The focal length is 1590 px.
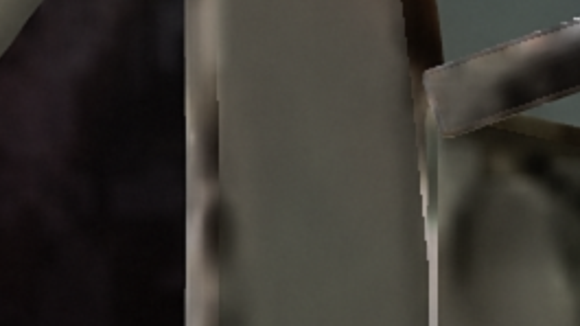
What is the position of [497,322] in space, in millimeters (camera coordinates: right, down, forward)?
(18, 14, 135)

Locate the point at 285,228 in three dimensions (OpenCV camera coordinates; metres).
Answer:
(0.000, 0.006, 0.137)

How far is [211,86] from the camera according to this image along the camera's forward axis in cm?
13.9

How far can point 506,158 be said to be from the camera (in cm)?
13.6

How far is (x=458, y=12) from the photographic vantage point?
22.3cm

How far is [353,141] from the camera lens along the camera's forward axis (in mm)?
138

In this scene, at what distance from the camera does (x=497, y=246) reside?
0.135 meters

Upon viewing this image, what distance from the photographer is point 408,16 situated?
138 mm

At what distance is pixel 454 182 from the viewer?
0.136m

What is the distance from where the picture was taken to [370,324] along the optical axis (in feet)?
0.445

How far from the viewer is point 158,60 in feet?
0.685

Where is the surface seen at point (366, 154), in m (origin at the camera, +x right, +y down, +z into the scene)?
(0.007, -0.001, 0.137)
